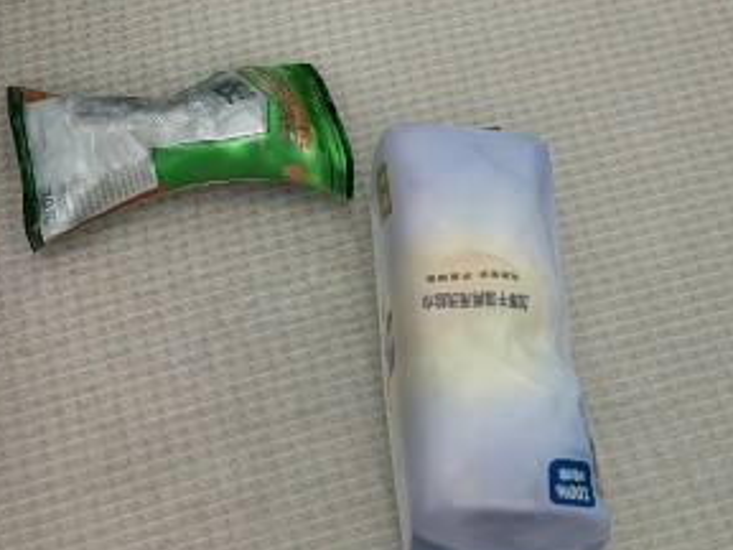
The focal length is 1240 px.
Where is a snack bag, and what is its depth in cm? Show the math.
Location: (77, 156)
Edges: (20, 169), (341, 124)
Apparent span = sqrt((341 - 20)^2 + (169 - 124)^2) = 324 px
Physical span: about 19.6 cm
Depth = focal length * physical span / apparent span = 1240 * 19.6 / 324 = 75.0 cm
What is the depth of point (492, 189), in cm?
65.7
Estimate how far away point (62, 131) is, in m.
0.733
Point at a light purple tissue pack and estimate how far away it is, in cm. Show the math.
Location: (489, 347)
Edges: (381, 365), (569, 340)
Apparent span = sqrt((569 - 381)^2 + (365 - 340)^2) = 190 px
Physical span: about 10.1 cm
Depth = focal length * physical span / apparent span = 1240 * 10.1 / 190 = 65.9 cm
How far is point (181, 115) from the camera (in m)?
0.731
